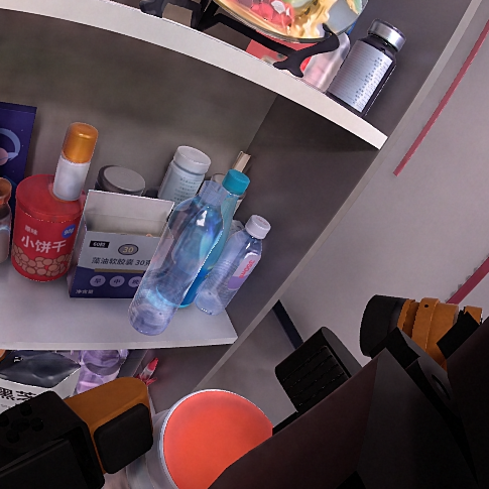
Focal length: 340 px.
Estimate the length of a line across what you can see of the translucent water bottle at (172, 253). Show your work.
True size ≈ 5.5 cm
Edge pixels: (158, 245), (199, 270)
Size in pixels = √((199 - 158)² + (270 - 245)²) = 48 px
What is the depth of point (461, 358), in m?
0.020
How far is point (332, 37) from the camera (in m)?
0.266
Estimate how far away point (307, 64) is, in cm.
33.9
